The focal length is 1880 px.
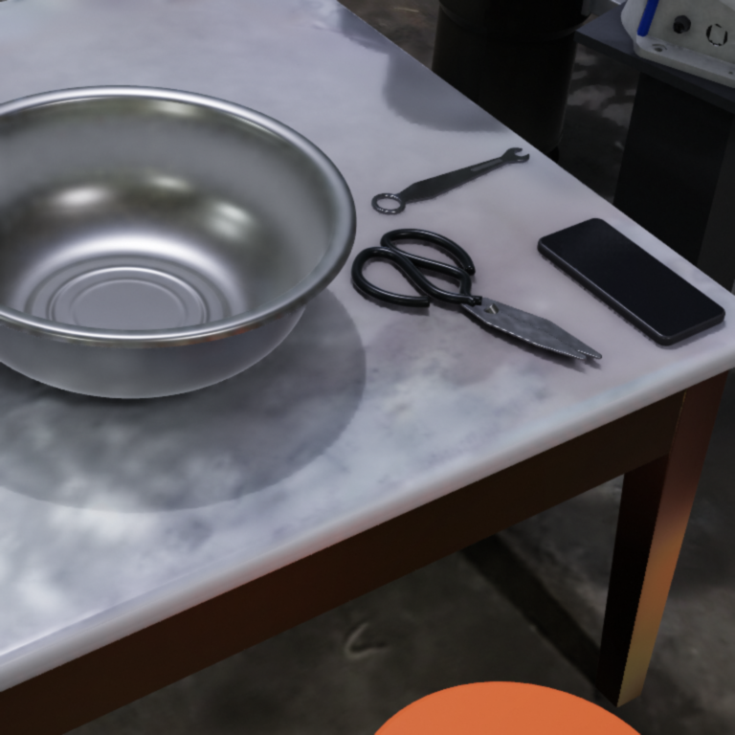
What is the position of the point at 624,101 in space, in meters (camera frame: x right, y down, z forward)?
(0.384, -0.397, 2.808)

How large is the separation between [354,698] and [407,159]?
1.743 ft

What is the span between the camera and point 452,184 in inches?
67.17

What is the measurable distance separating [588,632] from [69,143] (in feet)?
2.504

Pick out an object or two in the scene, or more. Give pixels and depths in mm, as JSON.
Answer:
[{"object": "metal wrench", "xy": [412, 193], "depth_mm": 1688}, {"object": "black-handled scissors", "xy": [534, 333], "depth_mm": 1532}, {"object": "black phone", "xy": [635, 293], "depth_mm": 1588}, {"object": "large steel bowl", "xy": [166, 235], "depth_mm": 1594}]

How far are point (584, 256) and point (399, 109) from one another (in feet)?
0.940

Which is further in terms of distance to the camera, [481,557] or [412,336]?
[481,557]

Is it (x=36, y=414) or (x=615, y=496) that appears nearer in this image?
(x=36, y=414)

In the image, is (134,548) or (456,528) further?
(456,528)

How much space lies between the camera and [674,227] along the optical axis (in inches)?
79.36

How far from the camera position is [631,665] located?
1.834 metres

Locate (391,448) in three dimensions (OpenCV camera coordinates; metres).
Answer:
(0.018, 0.061, 1.419)

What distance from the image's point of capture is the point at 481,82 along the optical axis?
2.496 meters

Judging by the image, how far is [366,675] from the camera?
1.872 meters

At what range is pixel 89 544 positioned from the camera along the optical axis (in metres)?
1.311

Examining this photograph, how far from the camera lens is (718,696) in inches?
74.53

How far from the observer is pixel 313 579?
4.665 ft

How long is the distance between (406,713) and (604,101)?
1587mm
